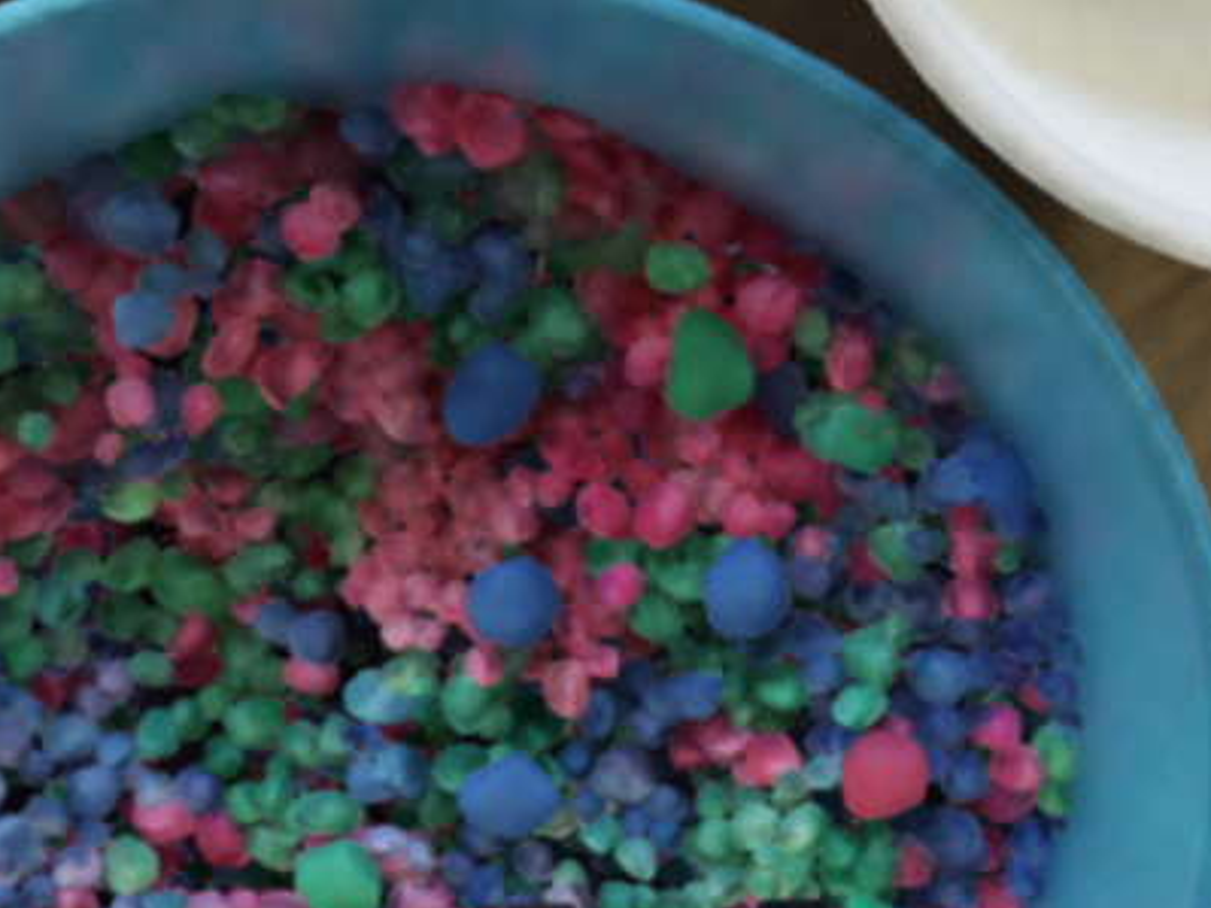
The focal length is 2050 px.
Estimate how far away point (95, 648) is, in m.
0.246
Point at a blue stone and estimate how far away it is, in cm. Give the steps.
Position in the image: (742, 581)
Edges: (735, 540), (756, 637)
Size in the image = √((756 - 735)² + (637 - 540)²) = 99 px
Actual size ≈ 1.1 cm
Distance from the camera = focal length · actual size / size in the image = 2050 · 1.1 / 99 = 22.8 cm
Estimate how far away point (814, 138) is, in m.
0.192
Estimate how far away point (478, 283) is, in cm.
22.7
